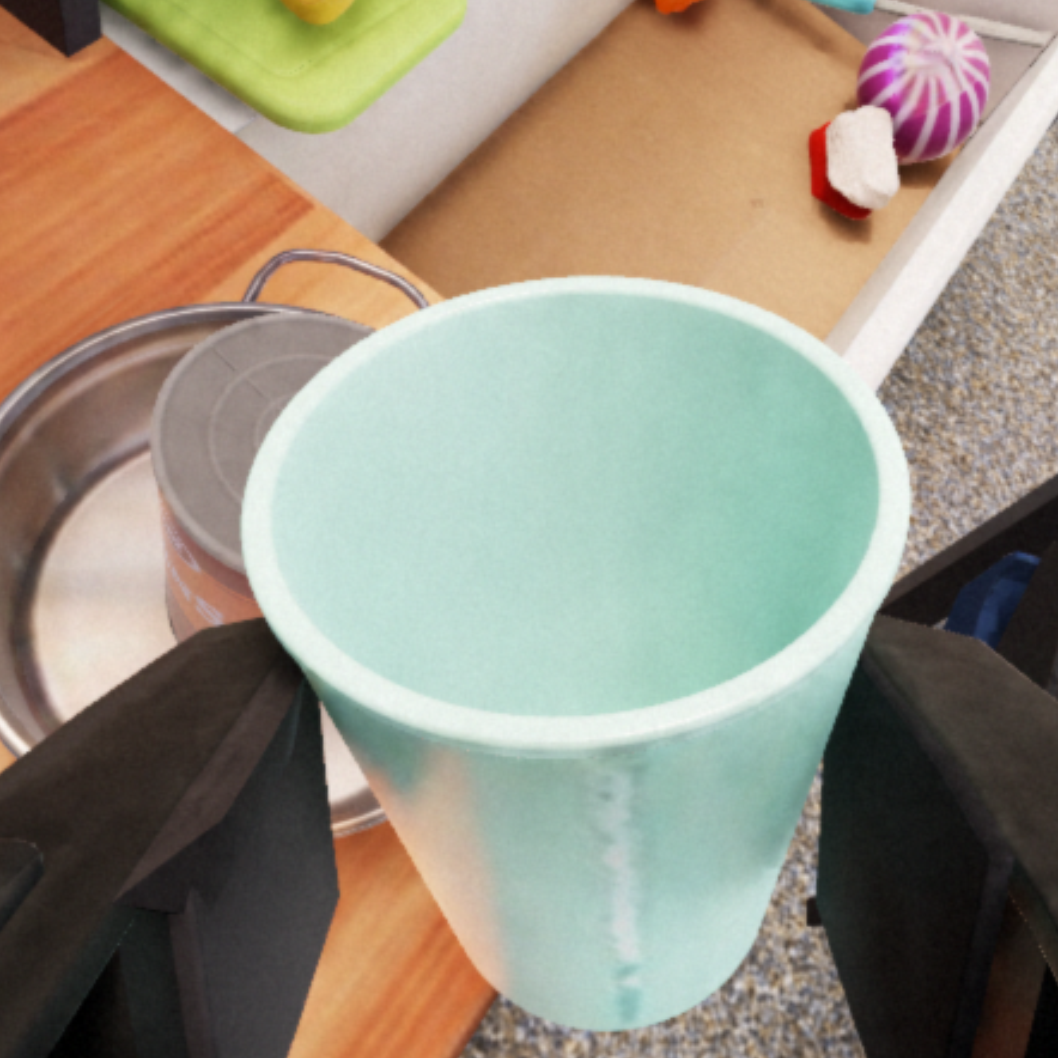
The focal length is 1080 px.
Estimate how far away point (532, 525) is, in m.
0.110
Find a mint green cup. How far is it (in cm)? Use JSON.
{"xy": [518, 482], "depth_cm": 10.5}
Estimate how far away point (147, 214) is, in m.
0.235
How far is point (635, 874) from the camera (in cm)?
8.0
